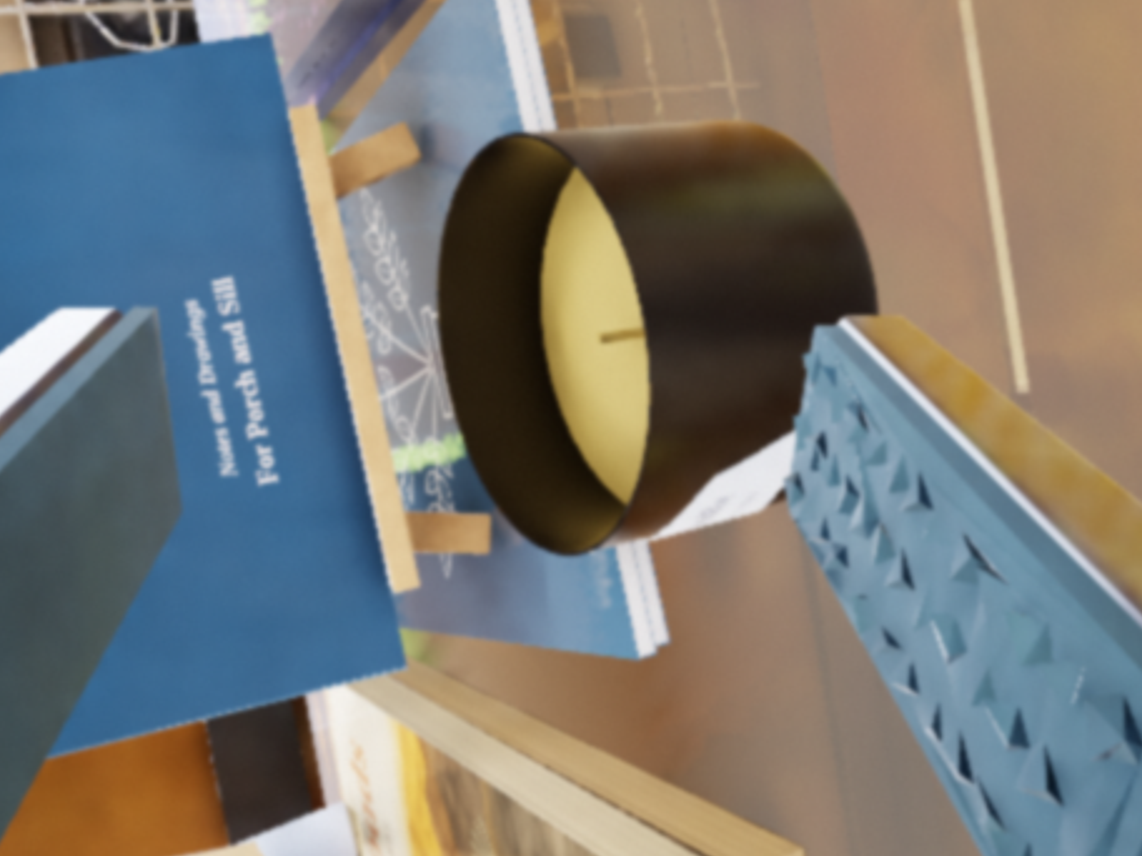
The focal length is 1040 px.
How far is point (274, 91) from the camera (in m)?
0.227
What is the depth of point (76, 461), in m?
0.072
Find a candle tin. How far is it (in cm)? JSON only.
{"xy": [614, 286], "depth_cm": 17.3}
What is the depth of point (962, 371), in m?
0.078
